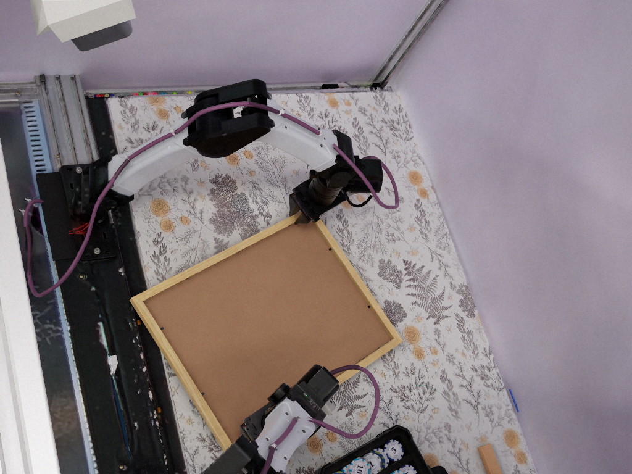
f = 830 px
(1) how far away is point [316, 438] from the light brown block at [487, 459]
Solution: ~1.2 ft
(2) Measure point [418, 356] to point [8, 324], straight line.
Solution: ~4.4 ft
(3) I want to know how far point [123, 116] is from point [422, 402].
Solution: ~2.7 ft
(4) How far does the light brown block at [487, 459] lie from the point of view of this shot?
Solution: ~5.4 ft
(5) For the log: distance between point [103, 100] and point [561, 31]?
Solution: ~3.0 ft
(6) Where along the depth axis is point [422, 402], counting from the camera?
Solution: ~5.4 ft
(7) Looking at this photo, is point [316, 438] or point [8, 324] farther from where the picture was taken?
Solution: point [316, 438]
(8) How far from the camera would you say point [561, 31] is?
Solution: ~4.9 ft
